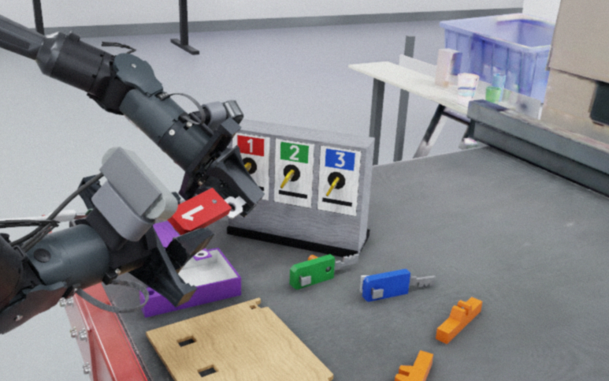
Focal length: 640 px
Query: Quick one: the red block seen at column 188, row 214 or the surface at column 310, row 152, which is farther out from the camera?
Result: surface at column 310, row 152
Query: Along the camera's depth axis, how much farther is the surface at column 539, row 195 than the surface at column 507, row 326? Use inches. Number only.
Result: 15.8
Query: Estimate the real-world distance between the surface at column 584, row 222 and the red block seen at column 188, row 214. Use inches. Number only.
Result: 29.8
